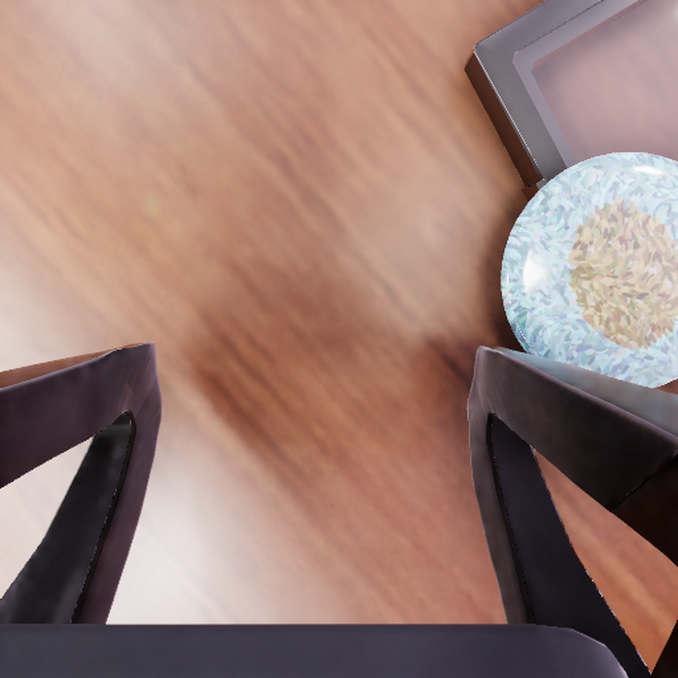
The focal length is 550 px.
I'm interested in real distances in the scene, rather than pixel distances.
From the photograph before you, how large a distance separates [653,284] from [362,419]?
0.061 metres

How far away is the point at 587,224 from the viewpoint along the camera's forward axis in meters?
0.098

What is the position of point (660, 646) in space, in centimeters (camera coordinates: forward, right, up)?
(12.2, 7.1, -6.8)

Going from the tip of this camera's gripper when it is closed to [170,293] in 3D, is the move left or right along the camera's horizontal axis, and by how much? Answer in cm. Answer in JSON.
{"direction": "left", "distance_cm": 3.0}

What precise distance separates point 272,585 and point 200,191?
8.6cm

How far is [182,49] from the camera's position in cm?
10.9

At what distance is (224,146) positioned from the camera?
0.364 feet

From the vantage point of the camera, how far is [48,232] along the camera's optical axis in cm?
11.3

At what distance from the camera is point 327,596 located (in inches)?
4.80

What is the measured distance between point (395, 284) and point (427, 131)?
0.031 meters

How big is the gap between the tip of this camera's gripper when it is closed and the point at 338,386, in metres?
0.015

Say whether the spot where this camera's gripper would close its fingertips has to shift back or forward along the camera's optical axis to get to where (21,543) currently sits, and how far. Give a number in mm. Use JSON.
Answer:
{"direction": "forward", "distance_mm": 19}

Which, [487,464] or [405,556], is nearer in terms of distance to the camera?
[487,464]

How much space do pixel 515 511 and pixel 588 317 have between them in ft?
0.129

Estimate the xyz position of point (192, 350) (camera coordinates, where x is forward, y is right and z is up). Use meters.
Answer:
(0.116, -0.031, -0.002)

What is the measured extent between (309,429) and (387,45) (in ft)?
0.259

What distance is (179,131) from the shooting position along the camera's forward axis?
111 mm

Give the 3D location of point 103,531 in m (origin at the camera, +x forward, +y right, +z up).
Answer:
(0.081, -0.034, -0.028)

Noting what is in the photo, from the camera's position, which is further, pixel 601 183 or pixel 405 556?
pixel 405 556

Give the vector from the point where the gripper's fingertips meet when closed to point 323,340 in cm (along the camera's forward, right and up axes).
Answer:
(1.3, 0.2, 0.7)

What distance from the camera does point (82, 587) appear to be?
0.076 m

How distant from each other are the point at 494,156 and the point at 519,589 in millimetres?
79

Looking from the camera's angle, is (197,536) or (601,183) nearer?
(601,183)

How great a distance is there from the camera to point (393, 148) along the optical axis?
0.363ft

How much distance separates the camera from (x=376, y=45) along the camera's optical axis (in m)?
0.108
